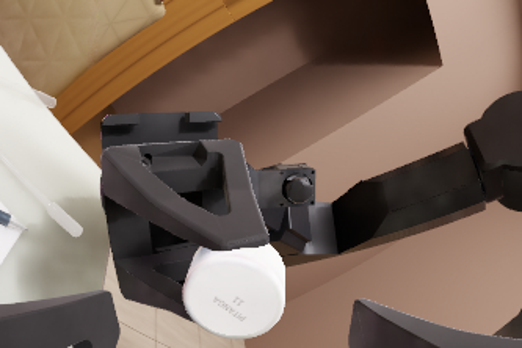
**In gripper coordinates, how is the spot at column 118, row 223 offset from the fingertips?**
left by 5.9 cm, up by 0.2 cm and forward by 6.3 cm

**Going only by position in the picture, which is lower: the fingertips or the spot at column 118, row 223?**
the fingertips

